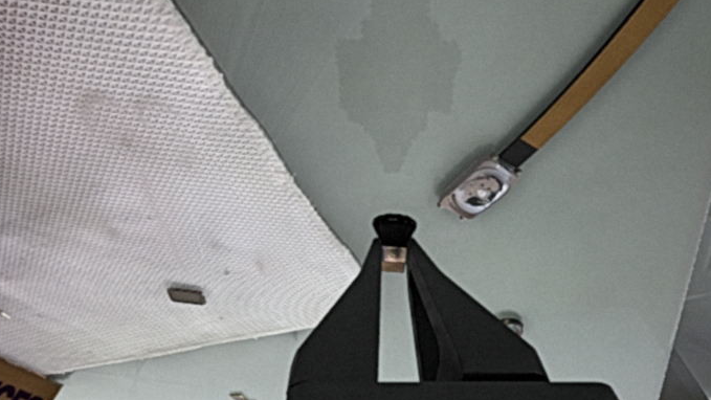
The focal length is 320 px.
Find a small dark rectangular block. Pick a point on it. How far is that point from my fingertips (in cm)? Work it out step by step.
Where the fingertips would meet: pixel (393, 248), depth: about 14.8 cm
Small dark rectangular block: pixel (192, 296), depth: about 25.1 cm
Ahead = object depth - fingertip depth = 25.1 - 14.8 = 10.3 cm
Right of the fingertips: about -15.2 cm
Down from the fingertips: about 6.7 cm
Straight-line distance = sqrt(ahead^2 + right^2 + down^2) = sqrt(10.3^2 + (-15.2)^2 + 6.7^2) = 19.5 cm
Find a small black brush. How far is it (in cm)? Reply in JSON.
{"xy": [393, 240], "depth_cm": 14.1}
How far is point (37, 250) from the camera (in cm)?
22.9
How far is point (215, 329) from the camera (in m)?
0.290
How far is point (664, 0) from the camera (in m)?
0.115
